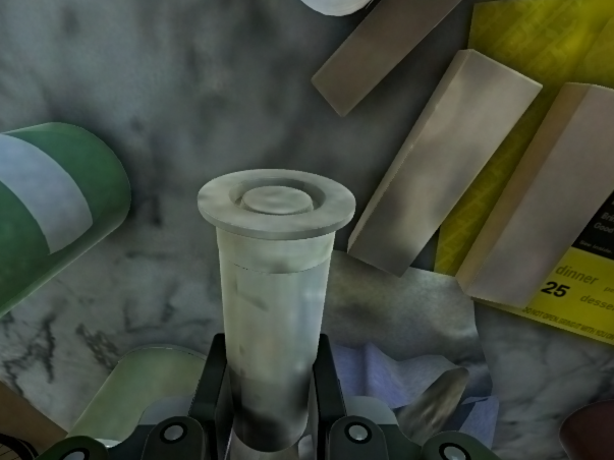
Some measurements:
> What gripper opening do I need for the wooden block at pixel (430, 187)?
Approx. 0.027 m
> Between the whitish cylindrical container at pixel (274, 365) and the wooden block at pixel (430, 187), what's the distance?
Approx. 0.082 m
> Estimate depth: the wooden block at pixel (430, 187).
Approx. 0.122 m
